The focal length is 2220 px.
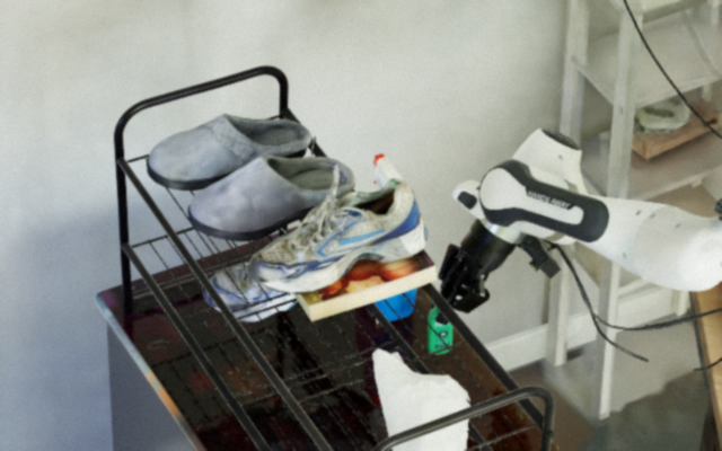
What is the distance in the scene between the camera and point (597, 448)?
178.33 inches

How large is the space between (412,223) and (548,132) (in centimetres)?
27.7

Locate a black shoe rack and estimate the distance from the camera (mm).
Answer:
[545,395], 2956 mm

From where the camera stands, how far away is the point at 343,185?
10.941ft

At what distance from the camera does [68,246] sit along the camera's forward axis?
3.92 m

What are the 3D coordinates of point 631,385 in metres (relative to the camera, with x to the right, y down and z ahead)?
(0.568, 0.336, 4.675)

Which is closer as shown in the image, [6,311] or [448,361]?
[448,361]

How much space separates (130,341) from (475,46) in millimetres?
938

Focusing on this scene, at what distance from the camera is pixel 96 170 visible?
3.84 m

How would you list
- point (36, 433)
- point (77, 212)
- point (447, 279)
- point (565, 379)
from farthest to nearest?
1. point (565, 379)
2. point (36, 433)
3. point (77, 212)
4. point (447, 279)

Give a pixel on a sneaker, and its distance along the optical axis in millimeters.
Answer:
(398, 229), 3195 millimeters

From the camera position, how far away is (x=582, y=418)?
180.81 inches

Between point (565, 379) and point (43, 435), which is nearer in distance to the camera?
point (43, 435)

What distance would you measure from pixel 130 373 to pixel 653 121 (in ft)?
3.89

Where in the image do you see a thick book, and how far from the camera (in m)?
(343,293), 3.170 m

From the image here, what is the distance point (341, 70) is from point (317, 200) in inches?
27.97

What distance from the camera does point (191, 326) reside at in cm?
360.4

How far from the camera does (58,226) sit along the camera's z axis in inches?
152.69

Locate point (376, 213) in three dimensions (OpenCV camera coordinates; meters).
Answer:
(0.022, -0.017, 3.248)

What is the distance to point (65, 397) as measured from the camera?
13.594 ft
